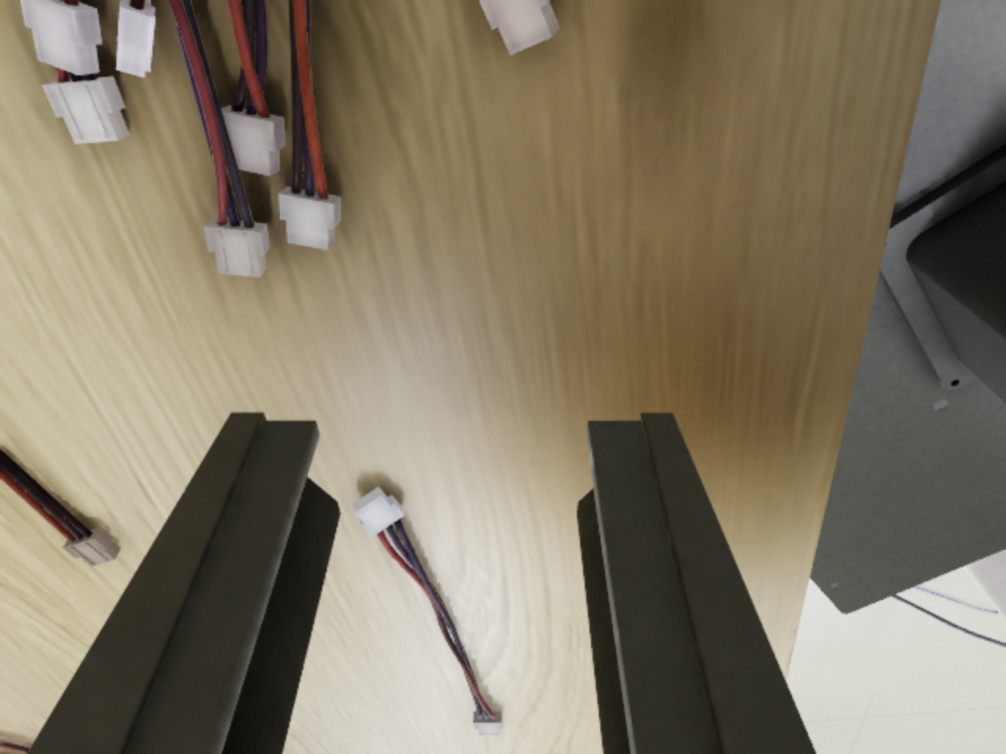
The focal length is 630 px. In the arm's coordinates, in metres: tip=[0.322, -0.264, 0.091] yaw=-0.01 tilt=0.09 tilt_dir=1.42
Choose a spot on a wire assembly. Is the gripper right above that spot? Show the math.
Wire assembly: at (379, 506)
Spot straight below the gripper: (466, 318)
Offset right in the picture ≈ -0.023 m
Offset up in the picture ≈ -0.051 m
Picture right, in the arm's axes = (cos(yaw), sin(yaw)) = (cos(-0.01), sin(-0.01)) = (1.000, -0.010)
Picture up, in the arm's axes = (-sin(yaw), cos(yaw)) = (0.010, 1.000)
Move = offset right × picture right + offset up × picture up = -0.023 × (1.000, -0.010) + (-0.051) × (0.010, 1.000) = (-0.024, -0.051) m
Goal = tip + move = (0.322, -0.264) + (-0.024, -0.051) = (0.298, -0.315) m
Distance to move = √((-0.024)² + (-0.051)²) = 0.056 m
Lined up (within 0.02 m)? 0.056 ≥ 0.02, so no
